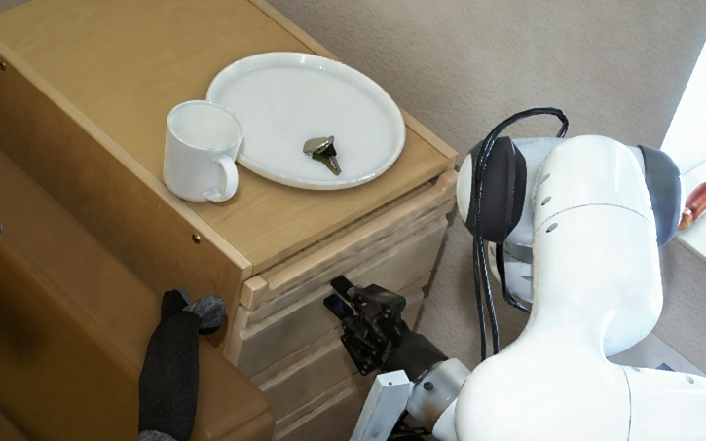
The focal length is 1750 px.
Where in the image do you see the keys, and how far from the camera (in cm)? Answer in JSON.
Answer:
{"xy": [322, 154], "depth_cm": 225.4}

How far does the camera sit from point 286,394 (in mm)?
2347

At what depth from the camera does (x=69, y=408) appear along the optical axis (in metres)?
2.120

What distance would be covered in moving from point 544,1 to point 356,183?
0.338 meters

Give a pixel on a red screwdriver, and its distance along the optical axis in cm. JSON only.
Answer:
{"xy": [703, 191], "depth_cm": 226.0}

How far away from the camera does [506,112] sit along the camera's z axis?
2.376 metres

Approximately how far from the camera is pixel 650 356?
230.1cm

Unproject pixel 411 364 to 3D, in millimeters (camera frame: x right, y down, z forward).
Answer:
(70, 173, 2103)

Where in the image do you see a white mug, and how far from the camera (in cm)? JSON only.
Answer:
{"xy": [209, 143], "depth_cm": 217.9}

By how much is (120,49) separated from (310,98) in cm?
26.3

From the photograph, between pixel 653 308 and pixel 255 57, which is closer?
pixel 653 308

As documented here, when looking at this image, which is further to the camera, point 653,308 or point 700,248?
point 700,248

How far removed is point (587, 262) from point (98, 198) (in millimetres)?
924

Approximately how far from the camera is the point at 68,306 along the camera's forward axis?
2.038m

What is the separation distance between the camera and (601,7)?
2193mm

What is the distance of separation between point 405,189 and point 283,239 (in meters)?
0.213

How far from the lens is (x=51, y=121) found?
7.401 ft

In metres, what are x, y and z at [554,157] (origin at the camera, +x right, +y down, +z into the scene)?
(0.183, -0.057, 1.588)

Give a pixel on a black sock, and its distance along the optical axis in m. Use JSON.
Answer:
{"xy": [162, 391], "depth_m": 1.954}

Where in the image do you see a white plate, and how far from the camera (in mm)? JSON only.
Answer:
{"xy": [328, 99], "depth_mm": 2344}

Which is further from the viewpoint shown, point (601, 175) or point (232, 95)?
point (232, 95)

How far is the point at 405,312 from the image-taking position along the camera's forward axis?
247.4 cm
